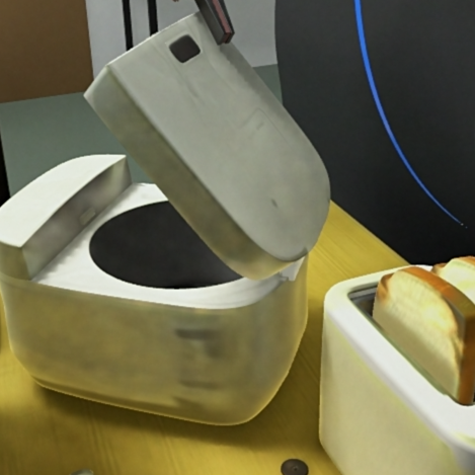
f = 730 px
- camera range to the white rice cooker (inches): 34.3
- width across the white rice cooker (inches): 12.9
